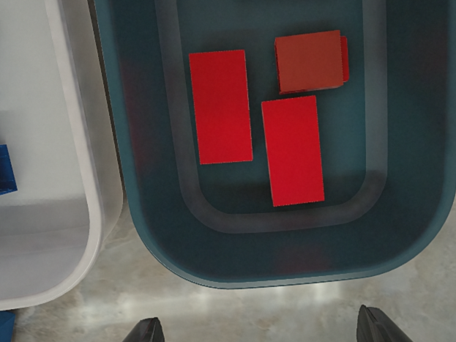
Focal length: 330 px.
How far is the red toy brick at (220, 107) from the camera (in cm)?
19.2
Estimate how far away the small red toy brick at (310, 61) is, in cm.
20.2
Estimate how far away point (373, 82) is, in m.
0.215
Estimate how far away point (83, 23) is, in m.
0.184
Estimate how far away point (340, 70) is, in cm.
20.0
